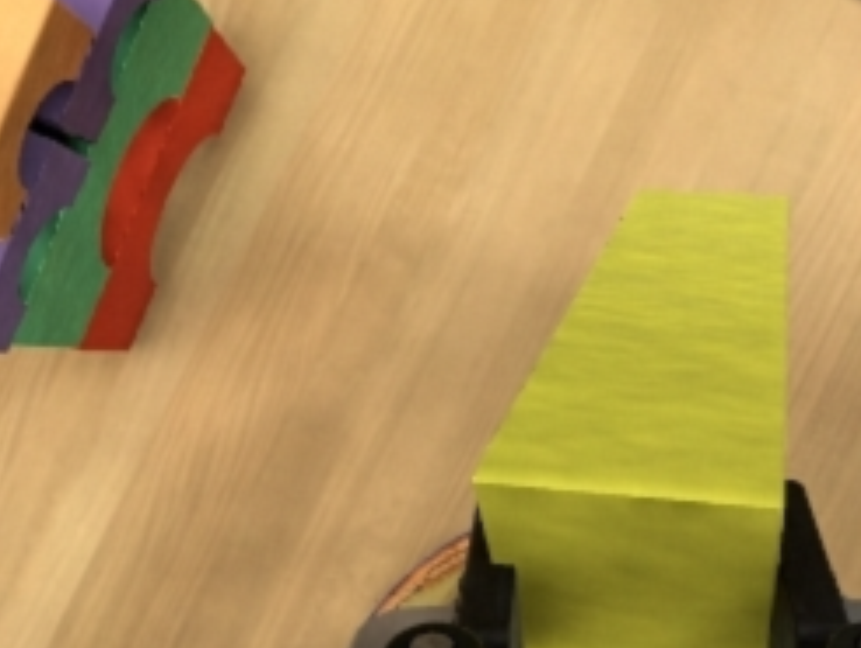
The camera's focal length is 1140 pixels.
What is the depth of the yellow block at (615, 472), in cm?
13.7
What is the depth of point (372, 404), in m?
0.559
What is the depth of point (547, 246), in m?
0.568
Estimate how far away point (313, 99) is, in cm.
55.6
